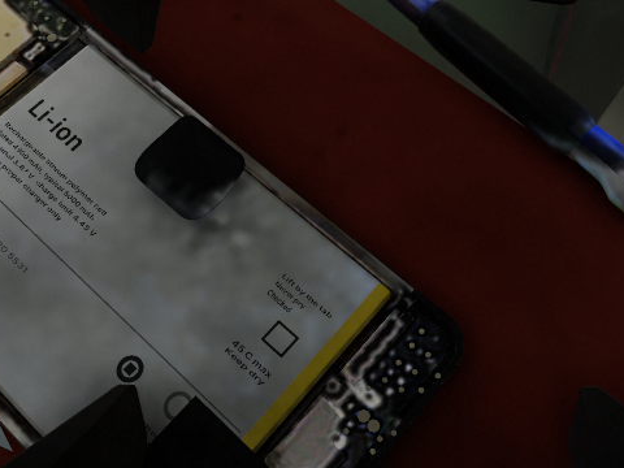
Operator: Do I correct left or right to get aligned with the white battery at pixel (47, 220)? Tell me briefly.
Robot: Looks like left.
Operator: What's the gripper-frame vertical offset between the gripper's line and the white battery at pixel (47, 220)? Answer in a sentence.
Robot: Nudge it 0.7 inches up.
Operator: From the fingertips, how far forward (along the gripper axis) is the white battery at pixel (47, 220)? Tell me briefly.
Robot: 1.4 inches or so.
Operator: Exercise: find the lateral displacement from the fingertips to the point at (239, 260). Answer in a sentence.
Robot: It's 0.9 inches to the left.
